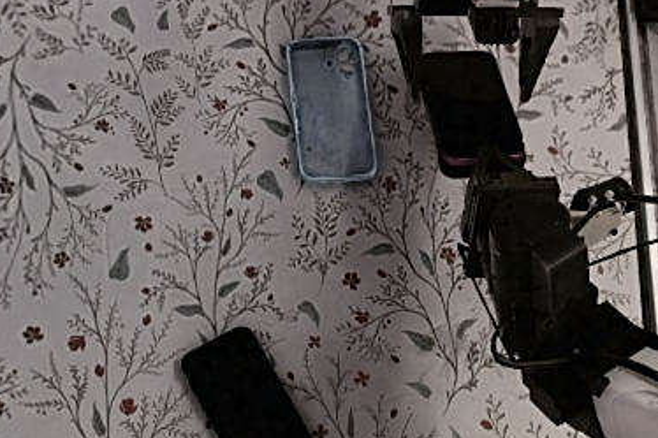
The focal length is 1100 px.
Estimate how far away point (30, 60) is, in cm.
107.1
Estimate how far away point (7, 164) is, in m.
1.036
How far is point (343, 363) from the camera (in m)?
1.006
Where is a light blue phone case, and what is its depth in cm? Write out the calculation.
Position in the image: (340, 159)
Opposite edges: (292, 114), (369, 105)
Size in pixels = √((369 - 292)² + (114 - 105)²) = 78 px
True size ≈ 7.8 cm
Distance = focal length · true size / size in pixels = 1100 · 7.8 / 78 = 110.0 cm
